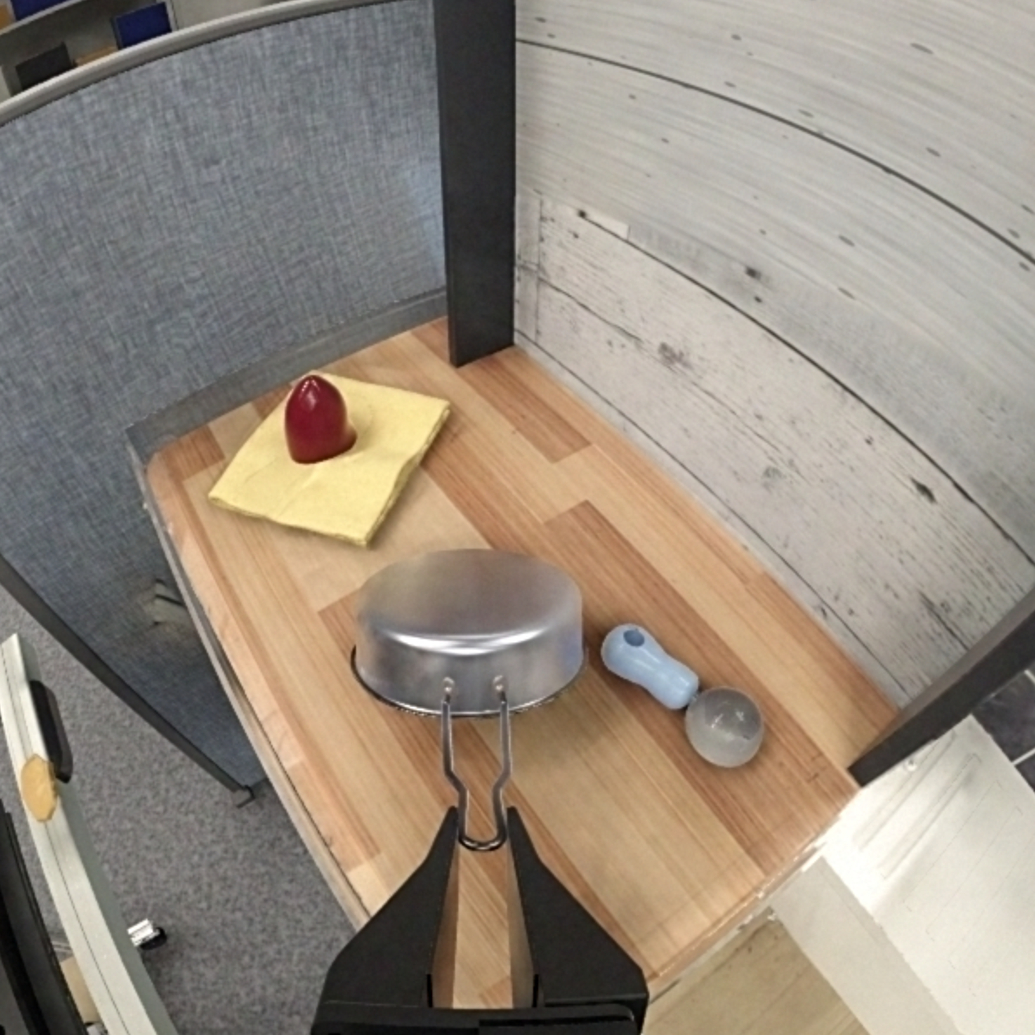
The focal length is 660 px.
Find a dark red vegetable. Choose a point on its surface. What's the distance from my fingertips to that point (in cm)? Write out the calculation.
Where the fingertips would meet: at (485, 823), depth ≈ 18.6 cm
Dark red vegetable: at (318, 421), depth ≈ 33.1 cm
Ahead = object depth - fingertip depth = 33.1 - 18.6 = 14.5 cm
Right of the fingertips ≈ -8.7 cm
Down from the fingertips ≈ -16.2 cm
Distance = √(ahead² + right² + down²) = √(14.5² + (-8.7)² + (-16.2)²) = 23.4 cm
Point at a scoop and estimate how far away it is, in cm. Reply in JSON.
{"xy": [723, 721], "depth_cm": 25.8}
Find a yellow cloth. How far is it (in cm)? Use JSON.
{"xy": [379, 471], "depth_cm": 34.4}
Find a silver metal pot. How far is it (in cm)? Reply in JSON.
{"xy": [440, 627], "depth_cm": 22.9}
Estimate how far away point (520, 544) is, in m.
0.33
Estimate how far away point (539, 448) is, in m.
0.37
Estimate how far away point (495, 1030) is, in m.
0.10
